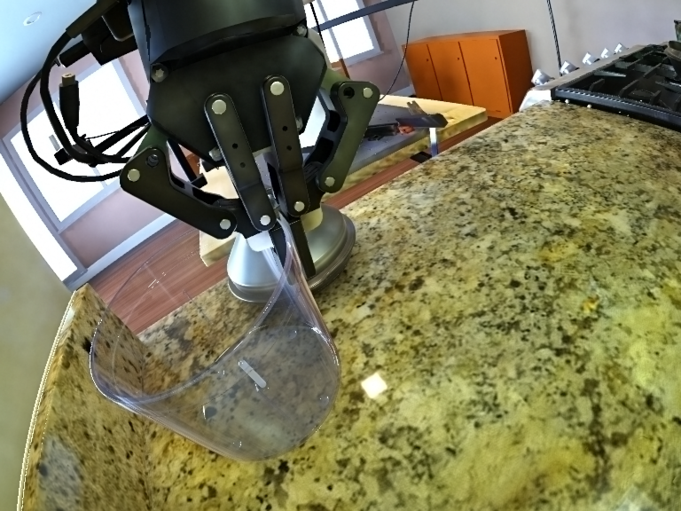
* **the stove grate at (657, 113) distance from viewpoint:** 31 centimetres.
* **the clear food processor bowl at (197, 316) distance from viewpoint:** 24 centimetres.
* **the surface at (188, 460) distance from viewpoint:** 21 centimetres.
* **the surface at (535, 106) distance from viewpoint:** 49 centimetres.
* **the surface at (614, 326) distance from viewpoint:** 17 centimetres.
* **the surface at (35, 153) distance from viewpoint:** 16 centimetres.
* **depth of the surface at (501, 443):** 15 centimetres.
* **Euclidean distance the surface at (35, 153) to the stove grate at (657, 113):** 72 centimetres.
